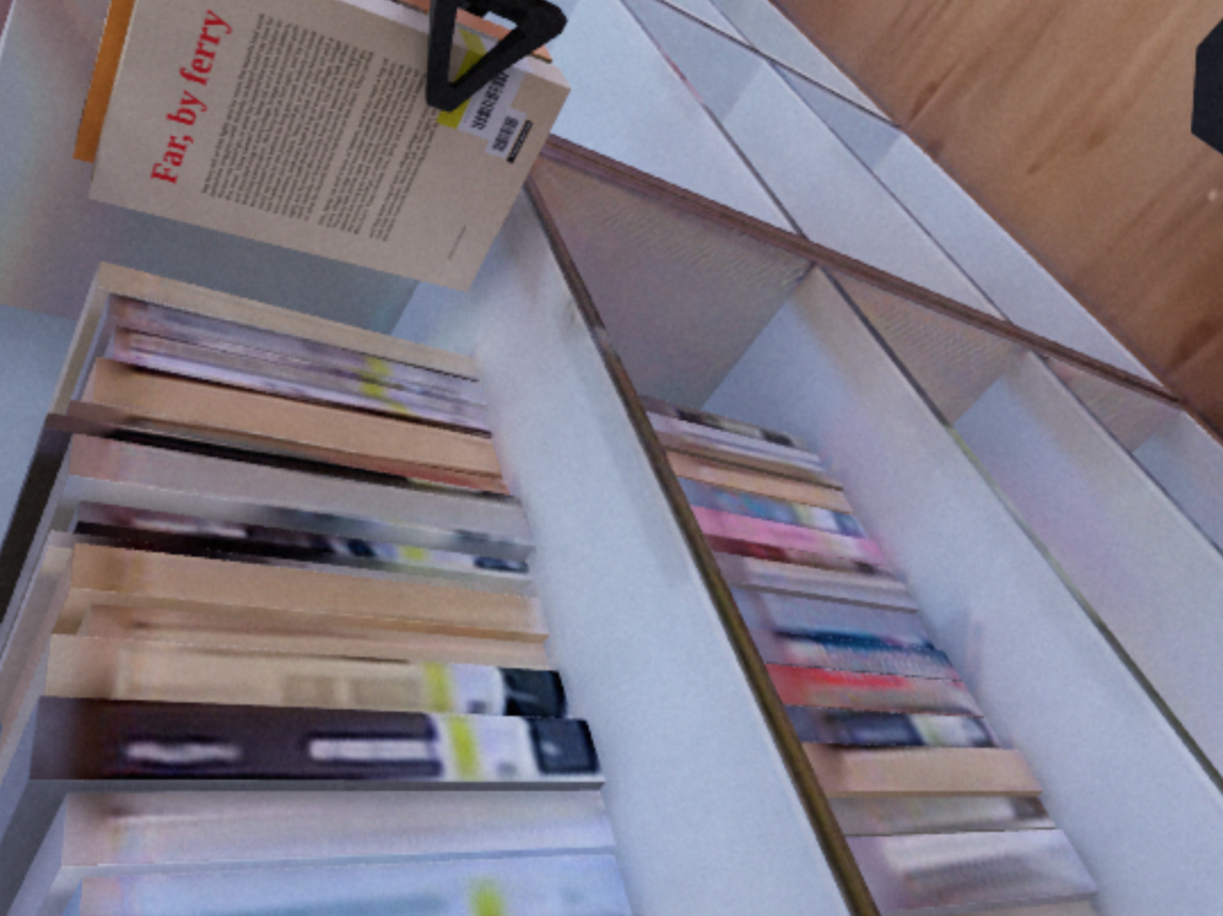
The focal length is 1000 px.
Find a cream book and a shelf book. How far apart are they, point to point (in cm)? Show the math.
Cream book: at (223, 123), depth ~ 49.1 cm
Shelf book: at (142, 821), depth ~ 31.5 cm
Gap in the image plane ~ 26.6 cm
Depth gap = 49.1 - 31.5 = 17.6 cm
Straight-line distance = sqrt(gap in the image plane**2 + depth gap**2) = sqrt(26.6**2 + 17.6**2) = 31.9 cm
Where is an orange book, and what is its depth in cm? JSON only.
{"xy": [117, 28], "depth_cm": 47.4}
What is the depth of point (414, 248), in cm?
57.2
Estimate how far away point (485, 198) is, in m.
0.563
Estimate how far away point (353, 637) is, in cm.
42.2
